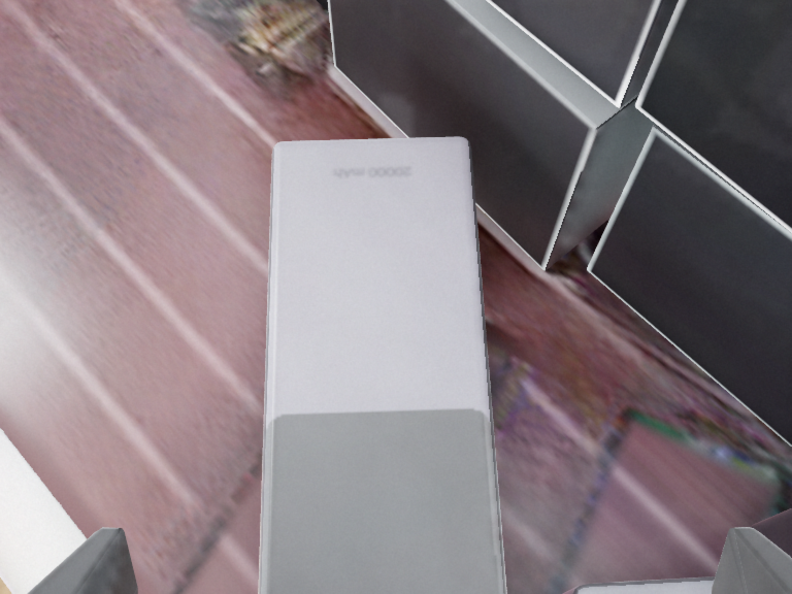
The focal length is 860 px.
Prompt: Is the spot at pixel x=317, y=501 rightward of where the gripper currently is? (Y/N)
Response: N

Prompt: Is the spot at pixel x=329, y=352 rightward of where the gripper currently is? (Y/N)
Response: N

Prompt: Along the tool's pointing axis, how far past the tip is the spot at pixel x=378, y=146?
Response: about 4.9 inches

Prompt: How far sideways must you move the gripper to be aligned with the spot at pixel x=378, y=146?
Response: left by 0.3 inches

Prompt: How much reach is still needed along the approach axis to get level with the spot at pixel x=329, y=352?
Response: about 3.1 inches

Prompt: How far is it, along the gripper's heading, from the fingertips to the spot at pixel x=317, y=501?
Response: about 2.0 inches

